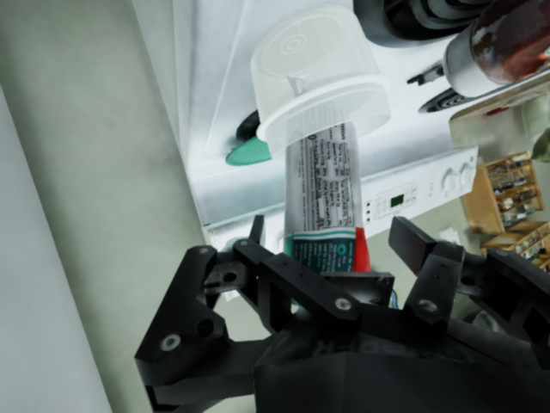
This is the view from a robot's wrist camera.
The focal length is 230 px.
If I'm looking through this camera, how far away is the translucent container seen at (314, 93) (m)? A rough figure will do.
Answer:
0.12 meters.
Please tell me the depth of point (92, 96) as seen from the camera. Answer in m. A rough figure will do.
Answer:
0.46 meters.
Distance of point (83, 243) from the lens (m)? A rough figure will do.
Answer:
0.44 meters.
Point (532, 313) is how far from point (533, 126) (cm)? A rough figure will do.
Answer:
133 centimeters.
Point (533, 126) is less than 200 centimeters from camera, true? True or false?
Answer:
True.
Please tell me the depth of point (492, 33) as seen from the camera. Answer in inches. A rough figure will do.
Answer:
6 inches.
